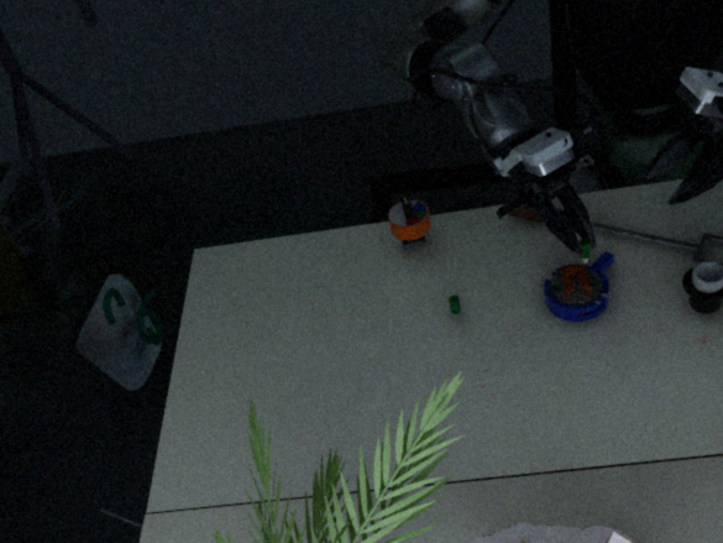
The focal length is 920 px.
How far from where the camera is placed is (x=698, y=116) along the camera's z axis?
3.010 ft

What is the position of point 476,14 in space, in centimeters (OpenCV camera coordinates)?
(13.5, -30.2, 108.3)

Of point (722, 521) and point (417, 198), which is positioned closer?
point (722, 521)

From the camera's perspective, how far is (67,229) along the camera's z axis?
261.6 centimetres

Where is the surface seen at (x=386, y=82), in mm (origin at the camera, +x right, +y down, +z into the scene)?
(77, -588, 2863)

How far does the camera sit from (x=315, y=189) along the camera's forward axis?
2538 millimetres

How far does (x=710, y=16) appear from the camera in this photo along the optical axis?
42.84 inches

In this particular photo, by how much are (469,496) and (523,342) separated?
198mm

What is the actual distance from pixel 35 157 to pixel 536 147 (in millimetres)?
1984

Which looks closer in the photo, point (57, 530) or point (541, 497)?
point (541, 497)

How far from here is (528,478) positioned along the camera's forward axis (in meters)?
0.879

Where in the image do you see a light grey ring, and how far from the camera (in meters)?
(713, 281), 0.979 meters

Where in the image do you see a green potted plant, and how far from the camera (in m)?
[423,457], 0.616 m

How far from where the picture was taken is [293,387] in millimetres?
1012

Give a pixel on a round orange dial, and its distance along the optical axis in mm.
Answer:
(404, 223), 1098 mm

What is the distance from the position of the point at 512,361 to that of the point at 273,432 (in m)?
0.264

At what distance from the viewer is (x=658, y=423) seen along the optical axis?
2.938 feet

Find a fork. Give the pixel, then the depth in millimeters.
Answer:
(674, 243), 1046 millimeters

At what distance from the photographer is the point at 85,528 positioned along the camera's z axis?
6.157 feet

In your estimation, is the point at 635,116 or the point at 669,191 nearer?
the point at 669,191

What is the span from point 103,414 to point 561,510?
146.4cm
